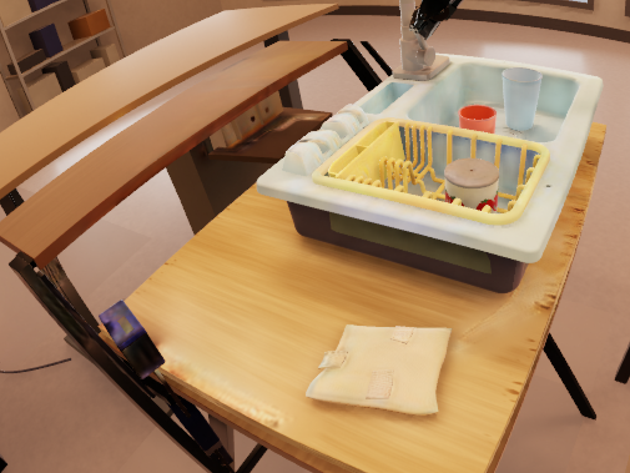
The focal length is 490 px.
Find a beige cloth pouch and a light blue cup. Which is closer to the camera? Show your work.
Beige cloth pouch: at (377, 375), depth: about 35.0 cm
Light blue cup: at (525, 84), depth: about 52.1 cm
Depths: 35.0 < 52.1
Answer: beige cloth pouch
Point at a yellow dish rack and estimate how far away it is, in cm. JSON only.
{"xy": [384, 156], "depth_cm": 45.6}
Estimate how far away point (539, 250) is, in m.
0.33
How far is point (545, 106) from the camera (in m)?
0.60
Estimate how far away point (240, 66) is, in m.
0.74
